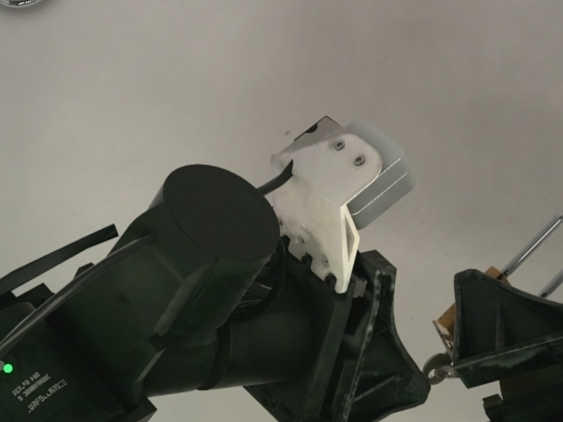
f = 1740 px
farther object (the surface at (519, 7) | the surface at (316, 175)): The surface at (519, 7).
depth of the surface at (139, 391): 768 millimeters.
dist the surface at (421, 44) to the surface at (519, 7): 73 millimeters.
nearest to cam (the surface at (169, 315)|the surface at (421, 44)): The surface at (169, 315).
